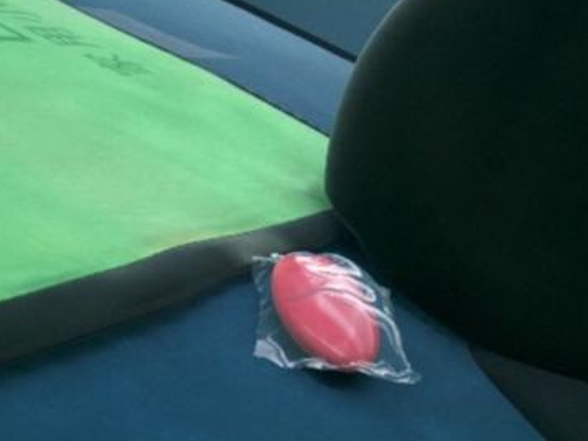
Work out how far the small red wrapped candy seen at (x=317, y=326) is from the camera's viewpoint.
I'd estimate 21.0 centimeters.
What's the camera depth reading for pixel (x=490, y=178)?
The camera is 25.3 centimeters from pixel (x=490, y=178).
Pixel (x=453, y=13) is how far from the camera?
It's about 27.6 centimeters away.
